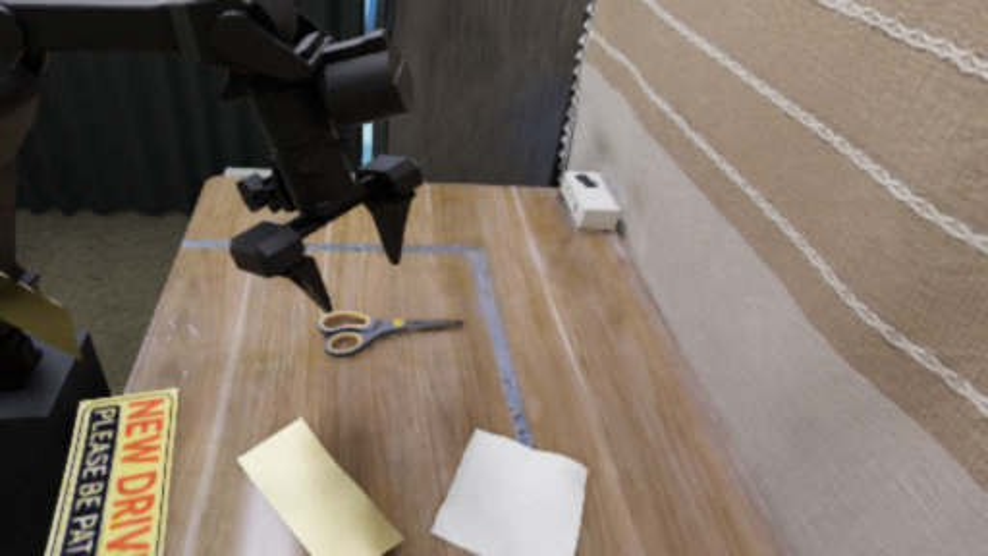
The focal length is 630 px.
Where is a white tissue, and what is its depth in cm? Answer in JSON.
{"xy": [496, 475], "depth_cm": 71.7}
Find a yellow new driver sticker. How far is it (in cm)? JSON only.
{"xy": [109, 510], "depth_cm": 62.7}
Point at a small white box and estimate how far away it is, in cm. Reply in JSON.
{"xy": [591, 188], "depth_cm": 118.6}
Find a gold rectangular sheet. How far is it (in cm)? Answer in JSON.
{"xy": [338, 504], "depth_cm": 66.1}
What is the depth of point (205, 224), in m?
1.020
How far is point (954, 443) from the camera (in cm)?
50.7
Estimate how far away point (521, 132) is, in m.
2.295
